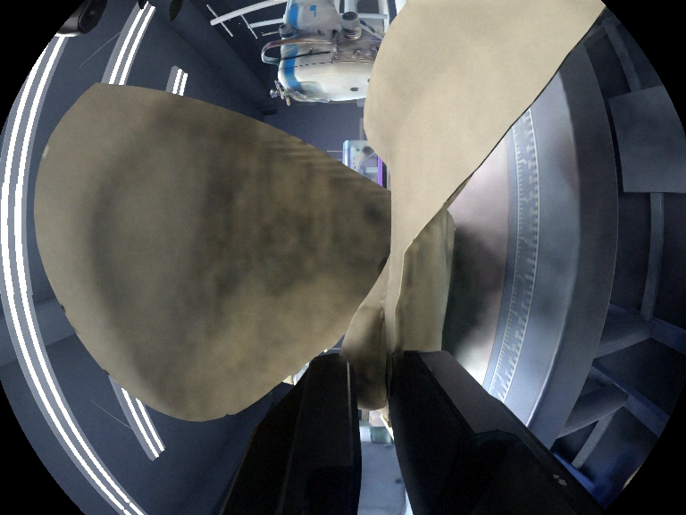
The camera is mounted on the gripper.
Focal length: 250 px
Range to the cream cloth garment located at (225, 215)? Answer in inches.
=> 2.5
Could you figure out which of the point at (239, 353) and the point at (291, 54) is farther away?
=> point at (291, 54)
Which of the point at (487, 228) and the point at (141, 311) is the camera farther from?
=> point at (487, 228)
